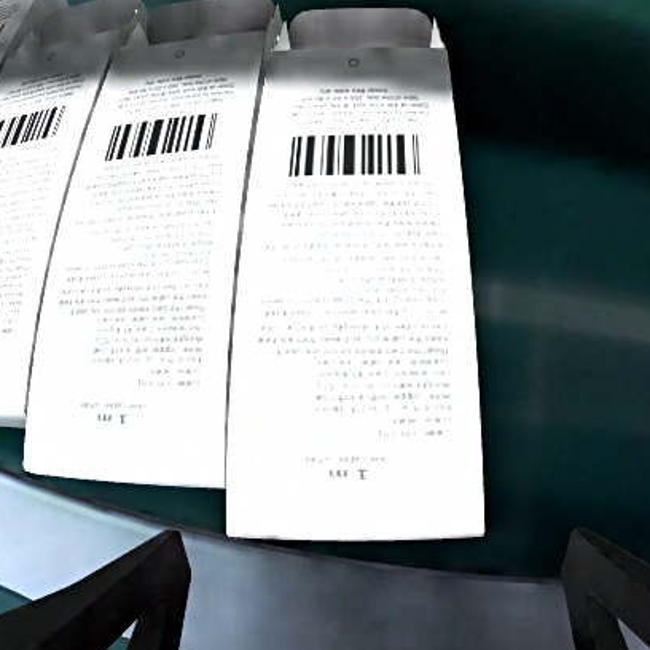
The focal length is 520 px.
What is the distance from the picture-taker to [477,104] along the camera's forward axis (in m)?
0.186

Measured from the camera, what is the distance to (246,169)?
0.151m

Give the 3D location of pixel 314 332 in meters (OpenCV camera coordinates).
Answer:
(-0.003, 0.002, 0.132)

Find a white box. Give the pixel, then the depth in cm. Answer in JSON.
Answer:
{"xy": [336, 389], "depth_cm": 12.7}

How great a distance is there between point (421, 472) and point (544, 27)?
0.679 ft

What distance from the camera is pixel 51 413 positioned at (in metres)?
0.132

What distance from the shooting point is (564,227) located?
6.54 inches

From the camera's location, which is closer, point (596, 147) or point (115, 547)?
point (115, 547)

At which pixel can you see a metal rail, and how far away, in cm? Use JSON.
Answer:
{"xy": [284, 604], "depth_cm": 12.9}

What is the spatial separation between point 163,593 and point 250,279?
81 millimetres

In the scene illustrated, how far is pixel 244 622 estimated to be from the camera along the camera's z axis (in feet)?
0.419

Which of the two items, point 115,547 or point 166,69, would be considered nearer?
point 115,547

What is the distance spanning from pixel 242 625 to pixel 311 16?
0.714 ft

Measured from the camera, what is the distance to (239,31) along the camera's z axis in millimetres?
197

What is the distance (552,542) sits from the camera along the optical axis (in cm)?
13.5

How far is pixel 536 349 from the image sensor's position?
0.154 m

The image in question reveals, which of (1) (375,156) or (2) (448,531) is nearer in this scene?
(2) (448,531)

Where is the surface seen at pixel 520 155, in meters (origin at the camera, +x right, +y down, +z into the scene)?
(0.071, -0.064, 0.177)

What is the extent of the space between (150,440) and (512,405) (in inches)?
4.10
